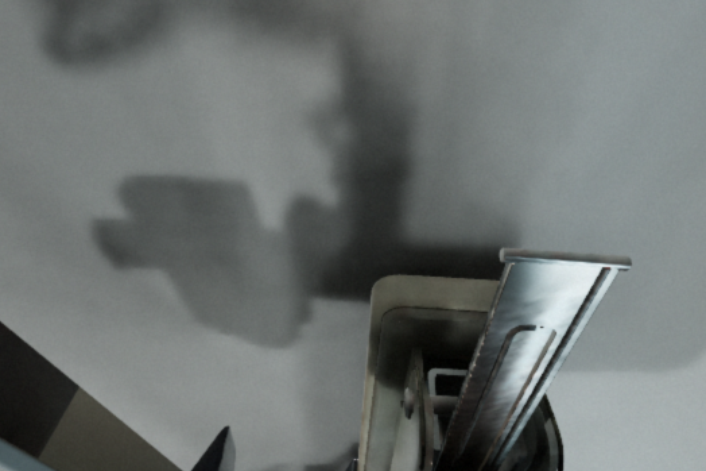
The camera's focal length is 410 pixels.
Prompt: How distant is pixel 12,243 from the gripper fingertips? Answer in a sentence.
Response: I estimate 4.1 inches.

Prompt: Up or down, in the image from the gripper's camera, to point the fingers at pixel 267,103? Tell me briefly.
Response: In the picture, up.

Prompt: Looking at this frame, should the TCP go left to align with pixel 267,103?
Response: Yes

